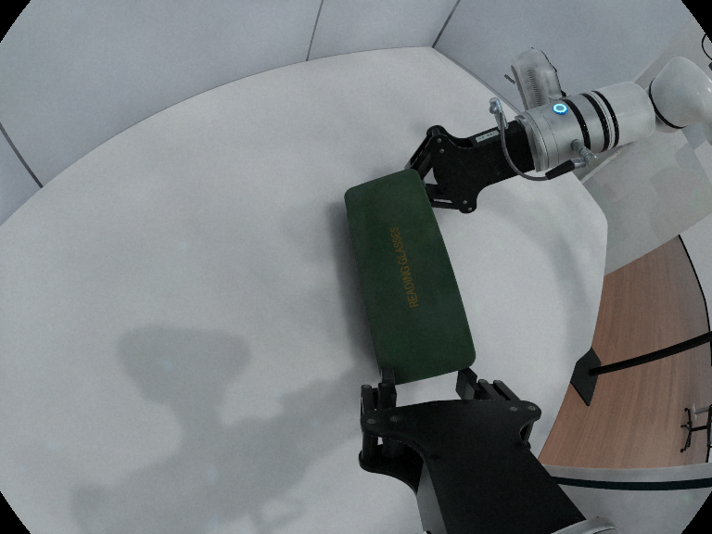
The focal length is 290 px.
Between point (277, 163) and the green glasses case near (414, 280), how far is it in centimetres? Round it. Answer in JSON.
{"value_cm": 18}
What distance separates point (378, 41) from point (523, 329) in centimetres? Round it. Answer in JSON.
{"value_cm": 54}
For this photo, is point (277, 163) or point (198, 362) closer to the camera? Answer in JSON.
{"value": "point (198, 362)"}
Determine the distance from point (431, 312) to point (576, 386). Use centimetres. Round it. Answer in JSON.
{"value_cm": 165}
I want to know how far point (523, 329) is from the camera. Use centimetres. Round it. Answer in JSON.
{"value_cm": 28}
I'd like the distance from the camera to the green glasses case near (414, 280). Use centimetres. Round it. Answer in JSON.
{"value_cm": 20}
Which sits in front relative to the camera, point (576, 386) or point (378, 41)? Answer in JSON.
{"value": "point (378, 41)"}
